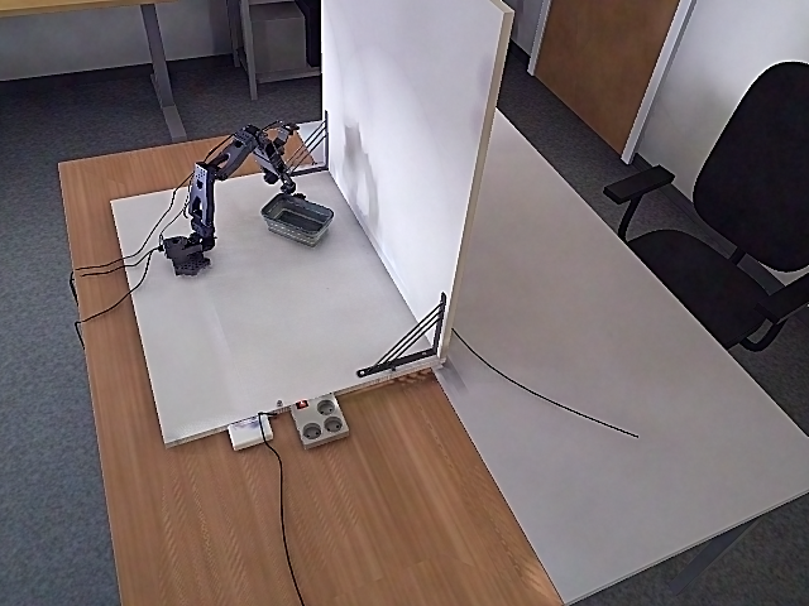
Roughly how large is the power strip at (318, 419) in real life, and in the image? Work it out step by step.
True size ≈ 9.6 cm
Edge pixels: (297, 427), (341, 412)
Size in the image = √((341 − 297)² + (427 − 412)²) = 46 px
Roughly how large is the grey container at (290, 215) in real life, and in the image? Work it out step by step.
True size ≈ 17.8 cm
Edge pixels: (263, 207), (328, 230)
Size in the image = √((328 − 263)² + (230 − 207)²) = 69 px
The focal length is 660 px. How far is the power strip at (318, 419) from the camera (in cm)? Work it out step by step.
Distance = focal length × true size / size in the image = 660 × 9.6 / 46 = 137.7 cm
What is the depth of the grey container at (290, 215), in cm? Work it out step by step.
Distance = focal length × true size / size in the image = 660 × 17.8 / 69 = 170.3 cm
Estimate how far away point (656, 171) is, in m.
2.178
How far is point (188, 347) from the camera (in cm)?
145.2
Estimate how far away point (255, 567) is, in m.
1.156
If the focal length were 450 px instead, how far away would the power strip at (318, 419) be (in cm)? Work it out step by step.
Distance = focal length × true size / size in the image = 450 × 9.6 / 46 = 93.9 cm
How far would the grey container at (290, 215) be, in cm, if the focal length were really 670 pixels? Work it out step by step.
Distance = focal length × true size / size in the image = 670 × 17.8 / 69 = 172.8 cm
